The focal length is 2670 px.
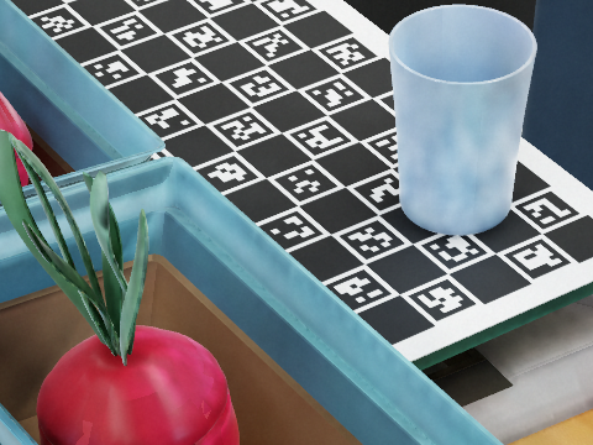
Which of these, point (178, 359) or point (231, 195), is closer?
point (178, 359)

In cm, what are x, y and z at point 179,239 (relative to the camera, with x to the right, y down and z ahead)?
(-3.2, 0.4, 72.1)

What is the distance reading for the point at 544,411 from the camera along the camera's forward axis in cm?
90.1

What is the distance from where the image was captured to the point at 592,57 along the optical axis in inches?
70.73

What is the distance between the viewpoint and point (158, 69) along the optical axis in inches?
39.14

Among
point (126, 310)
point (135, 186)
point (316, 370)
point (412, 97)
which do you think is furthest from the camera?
point (412, 97)

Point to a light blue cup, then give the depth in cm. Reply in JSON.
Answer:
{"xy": [457, 126], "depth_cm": 87.9}

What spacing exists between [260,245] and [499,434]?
21.7 cm

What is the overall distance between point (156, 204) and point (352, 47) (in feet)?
0.96

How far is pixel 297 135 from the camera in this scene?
3.149ft

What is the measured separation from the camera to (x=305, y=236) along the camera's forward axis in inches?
35.88

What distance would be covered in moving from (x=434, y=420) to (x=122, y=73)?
0.37 m

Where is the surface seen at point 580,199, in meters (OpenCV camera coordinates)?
(0.099, -0.008, 0.929)

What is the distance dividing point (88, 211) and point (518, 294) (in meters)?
0.22

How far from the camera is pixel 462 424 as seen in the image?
2.105 feet

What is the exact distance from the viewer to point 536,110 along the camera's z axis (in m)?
1.87

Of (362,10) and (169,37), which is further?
(362,10)

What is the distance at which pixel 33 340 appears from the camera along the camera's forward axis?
0.72 m

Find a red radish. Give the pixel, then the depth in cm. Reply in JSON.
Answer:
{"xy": [168, 402], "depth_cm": 64.7}
